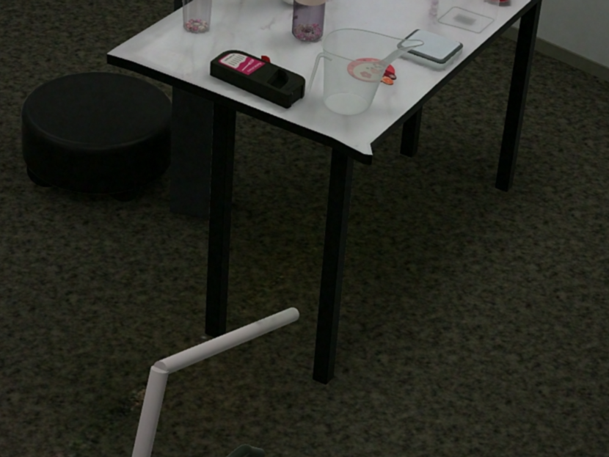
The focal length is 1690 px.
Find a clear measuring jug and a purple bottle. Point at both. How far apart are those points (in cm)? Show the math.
Clear measuring jug: at (364, 68), depth ≈ 379.6 cm
Purple bottle: at (304, 20), depth ≈ 411.0 cm
Offset in the image plane ≈ 20.7 cm
Depth offset = 411.0 − 379.6 = 31.4 cm
Straight-line distance = √(offset in the image plane² + depth offset²) = √(20.7² + 31.4²) = 37.6 cm
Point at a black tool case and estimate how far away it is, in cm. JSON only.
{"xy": [244, 67], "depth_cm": 394.4}
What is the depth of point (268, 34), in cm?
416.5
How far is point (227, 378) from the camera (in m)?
4.313
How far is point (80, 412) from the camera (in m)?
4.162
